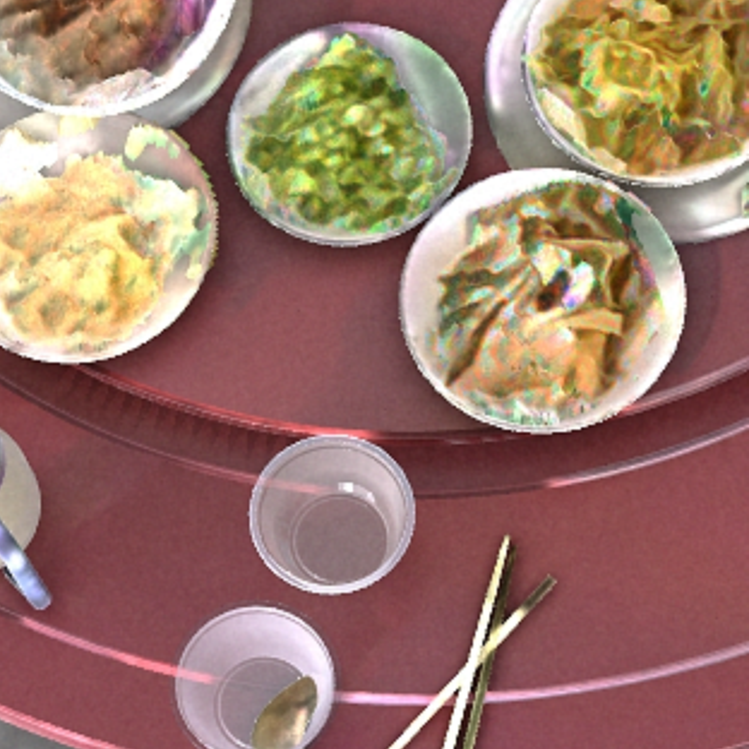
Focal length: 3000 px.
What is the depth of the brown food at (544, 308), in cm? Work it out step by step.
True size: about 19.4 cm
Opposite edges: (489, 416), (607, 189)
Size in pixels = sqrt((607 - 489)^2 + (416 - 189)^2) = 256 px
Distance from the camera = focal length * true size / size in pixels = 3000 * 19.4 / 256 = 227.3 cm
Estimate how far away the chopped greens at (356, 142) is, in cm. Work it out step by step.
True size: about 14.8 cm
Opposite edges: (271, 214), (415, 94)
Size in pixels = sqrt((415 - 271)^2 + (214 - 94)^2) = 187 px
Distance from the camera = focal length * true size / size in pixels = 3000 * 14.8 / 187 = 237.4 cm
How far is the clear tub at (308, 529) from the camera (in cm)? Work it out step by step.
True size: about 11.8 cm
Opposite edges: (249, 513), (415, 513)
Size in pixels = 415 - 249 = 166 px
Distance from the camera = focal length * true size / size in pixels = 3000 * 11.8 / 166 = 213.3 cm
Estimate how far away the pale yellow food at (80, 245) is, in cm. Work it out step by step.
True size: about 16.1 cm
Opposite edges: (44, 345), (113, 154)
Size in pixels = sqrt((113 - 44)^2 + (345 - 154)^2) = 203 px
Distance from the camera = focal length * true size / size in pixels = 3000 * 16.1 / 203 = 237.9 cm
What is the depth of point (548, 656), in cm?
215.3
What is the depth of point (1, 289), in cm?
224.0
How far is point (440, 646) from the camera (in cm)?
216.6
